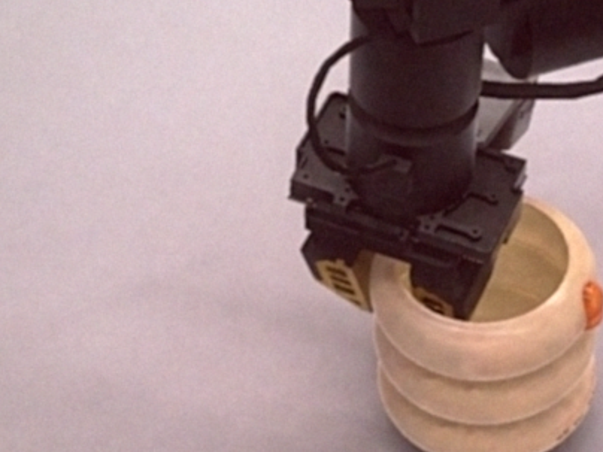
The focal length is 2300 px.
Q1. What's the depth to the point at (251, 254) in m? Roughly is fine. Just the number.
A1. 1.20

Q2. What's the depth to the point at (173, 26) in m? Roughly is fine. Just the number.
A2. 1.32

Q3. What's the depth to the point at (552, 443) in m? Roughly is fine. Just the number.
A3. 1.07

Q4. What's the depth to the point at (155, 419) in m? Roughly is fine. Just the number.
A4. 1.13

